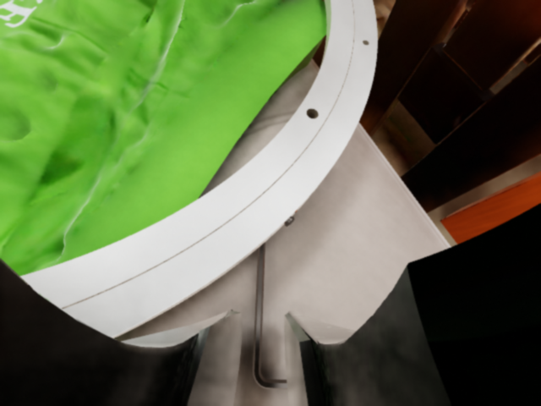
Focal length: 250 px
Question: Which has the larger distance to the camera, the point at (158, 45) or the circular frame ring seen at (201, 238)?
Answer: The point at (158, 45)

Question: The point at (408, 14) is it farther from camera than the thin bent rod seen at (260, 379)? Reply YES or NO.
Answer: YES

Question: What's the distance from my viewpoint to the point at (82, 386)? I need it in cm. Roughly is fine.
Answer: Approximately 2 centimeters

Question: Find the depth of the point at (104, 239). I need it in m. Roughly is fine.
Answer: Approximately 0.12 meters

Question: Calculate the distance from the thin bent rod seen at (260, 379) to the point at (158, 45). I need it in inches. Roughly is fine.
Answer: Approximately 8 inches

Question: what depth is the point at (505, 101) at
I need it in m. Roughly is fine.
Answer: Approximately 0.37 meters

